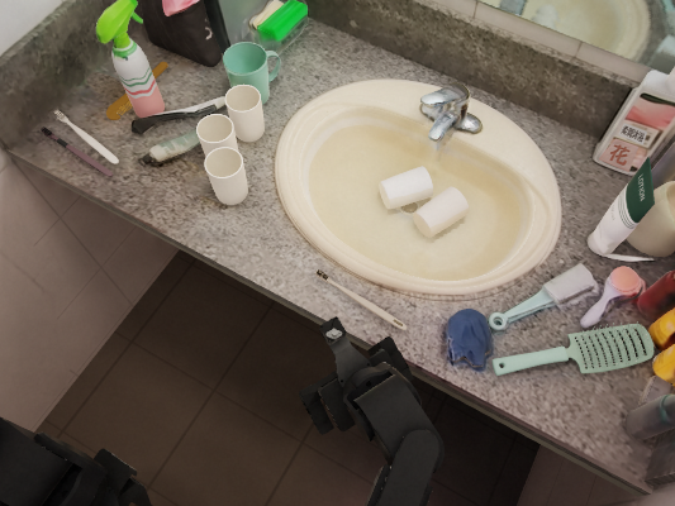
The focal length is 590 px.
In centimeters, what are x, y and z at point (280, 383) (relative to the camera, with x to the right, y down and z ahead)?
(-16.7, 38.5, 173.3)

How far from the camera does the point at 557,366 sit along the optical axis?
3.073ft

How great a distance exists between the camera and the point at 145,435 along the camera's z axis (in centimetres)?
166.8

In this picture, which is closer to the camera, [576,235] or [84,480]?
[84,480]

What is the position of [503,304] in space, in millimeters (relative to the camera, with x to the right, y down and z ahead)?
(281, 87, 986)

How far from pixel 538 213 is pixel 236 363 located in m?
1.047

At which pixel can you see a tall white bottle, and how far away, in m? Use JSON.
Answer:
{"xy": [640, 122], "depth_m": 0.997}

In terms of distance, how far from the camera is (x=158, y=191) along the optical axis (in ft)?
3.576

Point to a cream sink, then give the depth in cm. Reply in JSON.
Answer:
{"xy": [489, 154], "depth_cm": 113.2}

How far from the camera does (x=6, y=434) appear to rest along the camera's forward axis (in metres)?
0.617

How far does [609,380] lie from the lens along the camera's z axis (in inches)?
36.45

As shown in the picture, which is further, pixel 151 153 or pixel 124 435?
pixel 124 435

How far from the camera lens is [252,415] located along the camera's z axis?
5.552ft

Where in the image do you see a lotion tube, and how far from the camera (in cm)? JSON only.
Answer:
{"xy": [621, 228], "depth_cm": 93.4}

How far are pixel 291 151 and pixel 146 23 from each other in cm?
41.4

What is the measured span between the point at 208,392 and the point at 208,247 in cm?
81.6

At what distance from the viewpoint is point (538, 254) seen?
1017 millimetres

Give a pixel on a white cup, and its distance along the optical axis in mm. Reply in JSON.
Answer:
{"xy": [437, 215], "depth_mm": 1105}

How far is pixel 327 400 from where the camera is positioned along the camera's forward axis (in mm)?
744

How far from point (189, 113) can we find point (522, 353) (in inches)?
29.95

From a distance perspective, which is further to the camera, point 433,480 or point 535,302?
point 433,480
